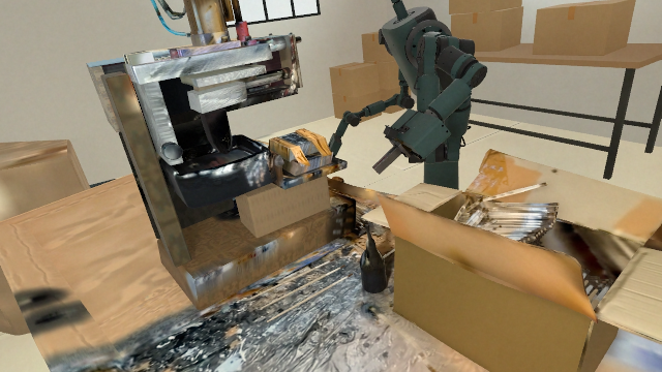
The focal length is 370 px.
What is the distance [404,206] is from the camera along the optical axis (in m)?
0.534

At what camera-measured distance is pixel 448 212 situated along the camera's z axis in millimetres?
721

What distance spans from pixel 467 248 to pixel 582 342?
0.548 ft

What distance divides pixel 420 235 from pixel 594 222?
0.906 feet

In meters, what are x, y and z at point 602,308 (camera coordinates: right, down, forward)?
(0.312, 0.141, 0.429)

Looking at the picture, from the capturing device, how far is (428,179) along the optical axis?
5.590 feet

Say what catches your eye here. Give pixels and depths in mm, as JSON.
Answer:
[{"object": "black bottle", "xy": [375, 284], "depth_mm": 728}]

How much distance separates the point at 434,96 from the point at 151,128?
0.741 meters

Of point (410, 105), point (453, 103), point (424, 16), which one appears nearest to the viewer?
point (453, 103)

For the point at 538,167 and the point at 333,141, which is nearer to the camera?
the point at 538,167

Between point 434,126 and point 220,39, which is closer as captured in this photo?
point 220,39

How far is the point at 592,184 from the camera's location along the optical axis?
624 millimetres

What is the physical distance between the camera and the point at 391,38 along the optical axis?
4.608 ft

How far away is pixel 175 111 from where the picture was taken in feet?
2.489

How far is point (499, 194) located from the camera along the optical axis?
0.675 meters

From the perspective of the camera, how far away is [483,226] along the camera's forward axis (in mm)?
651

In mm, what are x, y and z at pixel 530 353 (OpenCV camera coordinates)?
(266, 225, 500)

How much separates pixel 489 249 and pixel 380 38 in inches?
62.18
